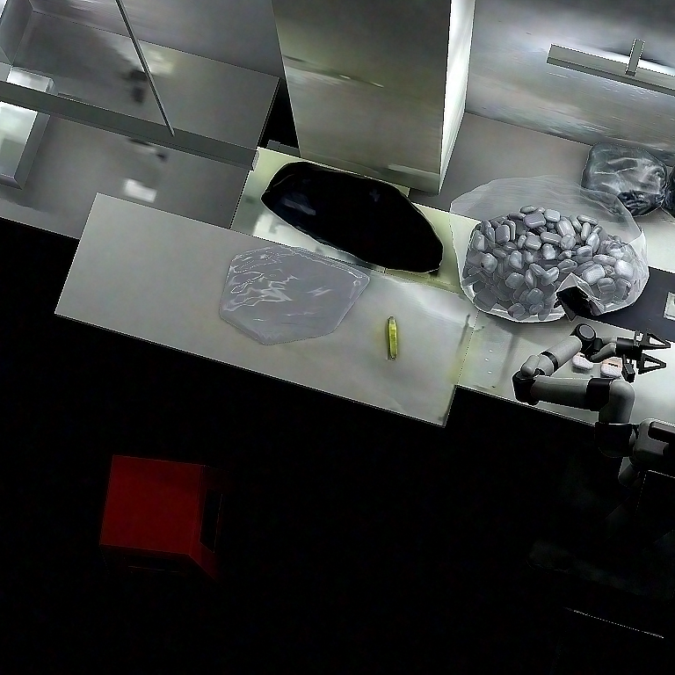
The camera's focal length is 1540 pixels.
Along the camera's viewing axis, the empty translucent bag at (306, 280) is 15 ft out.
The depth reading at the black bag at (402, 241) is 15 ft.
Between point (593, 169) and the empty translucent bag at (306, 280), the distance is 3 ft.
